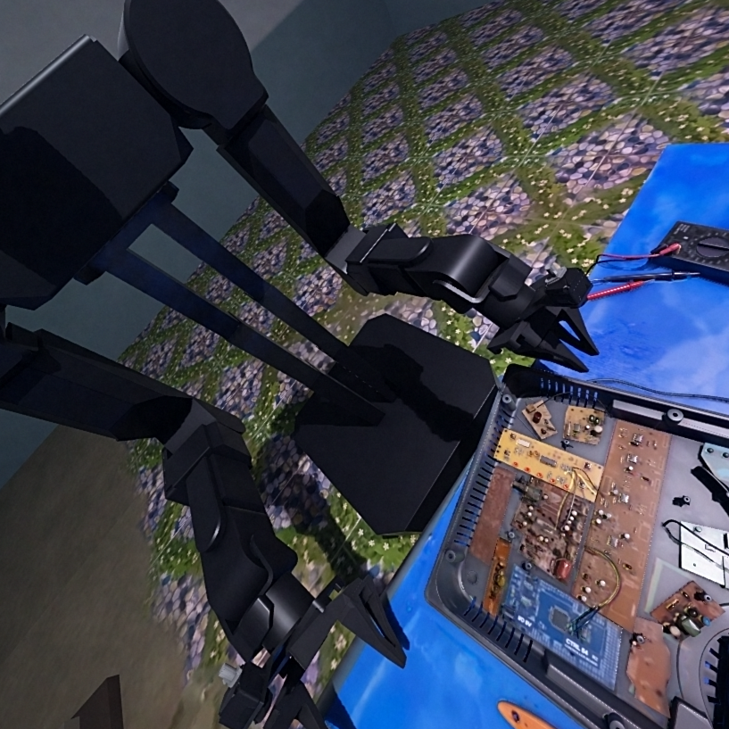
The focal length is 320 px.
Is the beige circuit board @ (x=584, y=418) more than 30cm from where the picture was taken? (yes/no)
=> yes
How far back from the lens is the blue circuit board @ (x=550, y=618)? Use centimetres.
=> 33.1
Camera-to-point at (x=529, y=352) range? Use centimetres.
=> 35.8
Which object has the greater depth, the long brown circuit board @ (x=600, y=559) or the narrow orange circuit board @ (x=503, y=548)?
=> narrow orange circuit board
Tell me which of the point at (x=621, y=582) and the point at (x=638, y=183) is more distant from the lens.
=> point at (x=638, y=183)
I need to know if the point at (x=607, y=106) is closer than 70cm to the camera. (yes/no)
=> no
